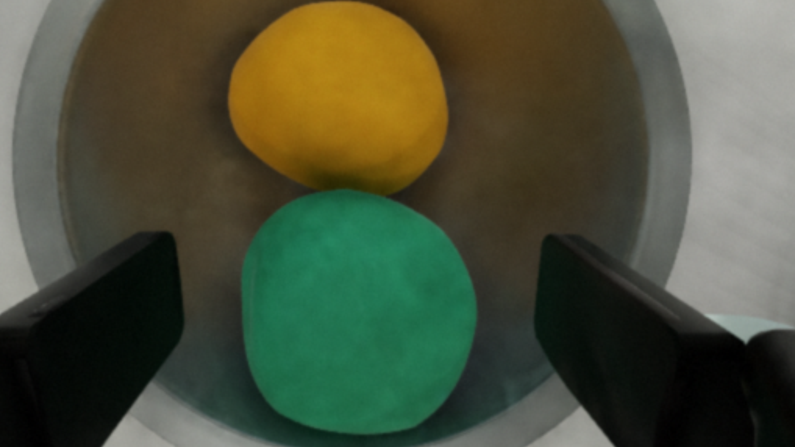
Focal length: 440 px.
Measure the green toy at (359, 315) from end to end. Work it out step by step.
Physical size ≈ 5.8 cm
Opposite edges: (359, 190), (359, 434)
Size in the image = 434 − 190 = 244 px
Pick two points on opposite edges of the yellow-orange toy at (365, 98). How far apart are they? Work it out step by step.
Physical size ≈ 5.9 cm
Opposite edges: (229, 88), (446, 105)
Size in the image = √((446 − 229)² + (105 − 88)²) = 218 px
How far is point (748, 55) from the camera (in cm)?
10.8
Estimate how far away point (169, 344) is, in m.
0.080
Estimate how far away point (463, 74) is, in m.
0.150
